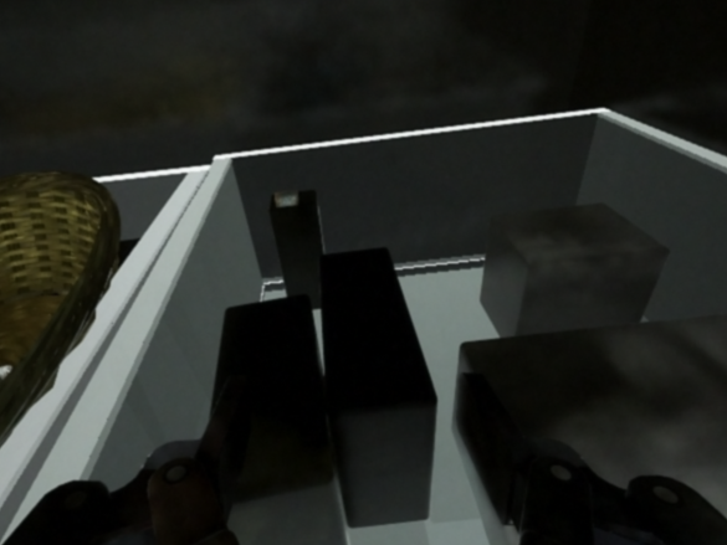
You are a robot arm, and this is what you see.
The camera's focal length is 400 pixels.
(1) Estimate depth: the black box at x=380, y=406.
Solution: 145 mm.
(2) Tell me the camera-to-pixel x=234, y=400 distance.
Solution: 116 mm.
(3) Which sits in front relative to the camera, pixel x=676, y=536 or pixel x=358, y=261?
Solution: Pixel x=676, y=536.
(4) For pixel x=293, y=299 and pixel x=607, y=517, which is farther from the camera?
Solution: Pixel x=293, y=299.
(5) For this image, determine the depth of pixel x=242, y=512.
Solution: 127 mm.
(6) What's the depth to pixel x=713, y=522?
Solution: 87 mm.
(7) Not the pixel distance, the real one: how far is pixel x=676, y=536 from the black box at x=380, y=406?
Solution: 80 mm.
